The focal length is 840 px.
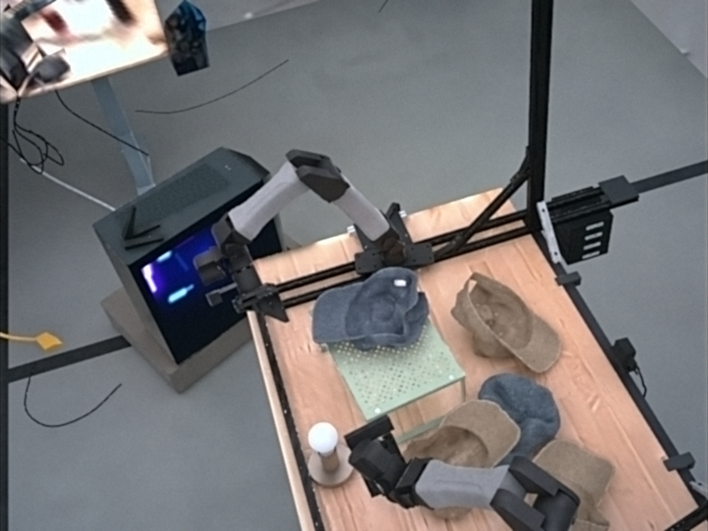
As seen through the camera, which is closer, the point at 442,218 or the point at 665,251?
the point at 442,218

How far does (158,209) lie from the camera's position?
8.728 feet

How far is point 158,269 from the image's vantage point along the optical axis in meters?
2.612

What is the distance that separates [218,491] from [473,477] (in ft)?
5.308

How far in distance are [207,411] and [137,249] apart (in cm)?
70.1

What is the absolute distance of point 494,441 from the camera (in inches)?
67.53

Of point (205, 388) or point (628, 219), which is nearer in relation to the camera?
point (205, 388)

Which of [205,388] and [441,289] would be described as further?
[205,388]

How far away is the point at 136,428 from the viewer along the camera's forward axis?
9.657 ft

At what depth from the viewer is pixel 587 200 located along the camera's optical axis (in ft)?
7.313

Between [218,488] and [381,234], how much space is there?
1.207 m

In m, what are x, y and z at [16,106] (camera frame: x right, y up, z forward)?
(-1.170, 0.551, 2.918)

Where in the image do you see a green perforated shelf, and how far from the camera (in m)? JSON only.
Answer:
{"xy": [421, 392], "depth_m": 1.732}

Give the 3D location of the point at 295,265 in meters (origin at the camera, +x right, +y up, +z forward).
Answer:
(-0.153, -0.001, 2.204)

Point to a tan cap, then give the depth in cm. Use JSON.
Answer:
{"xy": [514, 326], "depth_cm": 199.0}

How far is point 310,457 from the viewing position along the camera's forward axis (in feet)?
5.952

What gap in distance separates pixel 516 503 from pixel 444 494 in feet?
0.512

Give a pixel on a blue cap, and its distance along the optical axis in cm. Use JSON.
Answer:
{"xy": [395, 296], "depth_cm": 189.8}

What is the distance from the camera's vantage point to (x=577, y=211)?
218.3cm

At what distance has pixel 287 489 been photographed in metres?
2.723
